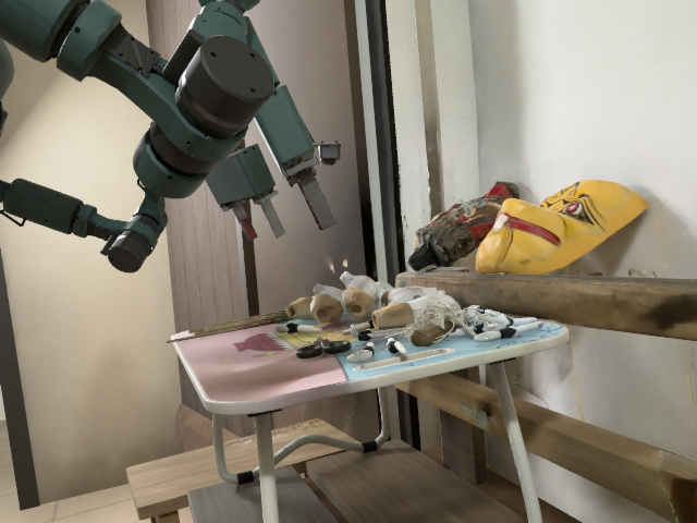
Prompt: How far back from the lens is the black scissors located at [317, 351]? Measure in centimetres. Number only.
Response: 69.1

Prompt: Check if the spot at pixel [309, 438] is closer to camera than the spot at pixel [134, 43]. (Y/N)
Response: N.

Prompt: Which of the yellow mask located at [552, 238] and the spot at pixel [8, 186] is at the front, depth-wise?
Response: yellow mask located at [552, 238]

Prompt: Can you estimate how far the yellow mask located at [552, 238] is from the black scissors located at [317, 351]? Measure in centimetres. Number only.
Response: 36.5

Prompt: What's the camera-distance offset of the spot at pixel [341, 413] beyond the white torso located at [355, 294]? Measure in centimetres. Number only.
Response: 47.3

